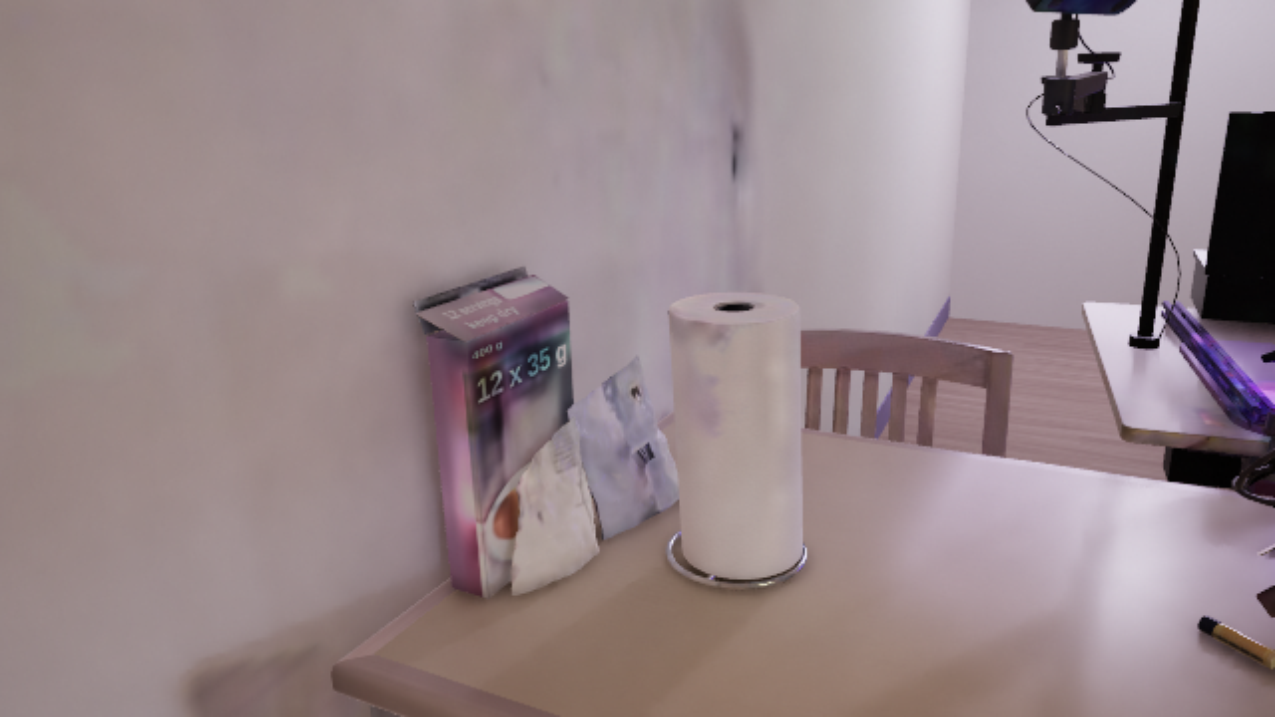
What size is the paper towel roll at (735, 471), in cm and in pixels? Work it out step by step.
Actual size ≈ 29.8 cm
Endpoints: (733, 292), (737, 579)
Size in the image = √((737 - 733)² + (579 - 292)²) = 287 px
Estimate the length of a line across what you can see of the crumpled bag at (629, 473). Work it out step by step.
Actual size ≈ 17.6 cm
Endpoints: (600, 386), (645, 521)
Size in the image = √((645 - 600)² + (521 - 386)²) = 142 px
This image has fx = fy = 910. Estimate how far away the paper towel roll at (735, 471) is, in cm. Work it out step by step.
Distance = focal length × actual size / size in the image = 910 × 29.8 / 287 = 94.5 cm
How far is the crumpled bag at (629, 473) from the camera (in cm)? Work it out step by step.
Distance = focal length × actual size / size in the image = 910 × 17.6 / 142 = 112.8 cm
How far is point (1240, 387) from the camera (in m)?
1.262
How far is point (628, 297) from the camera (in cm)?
133.4
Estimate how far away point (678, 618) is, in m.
0.895
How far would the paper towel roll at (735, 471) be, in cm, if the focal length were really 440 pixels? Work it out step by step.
Distance = focal length × actual size / size in the image = 440 × 29.8 / 287 = 45.7 cm
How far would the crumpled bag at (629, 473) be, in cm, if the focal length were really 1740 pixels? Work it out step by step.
Distance = focal length × actual size / size in the image = 1740 × 17.6 / 142 = 215.7 cm
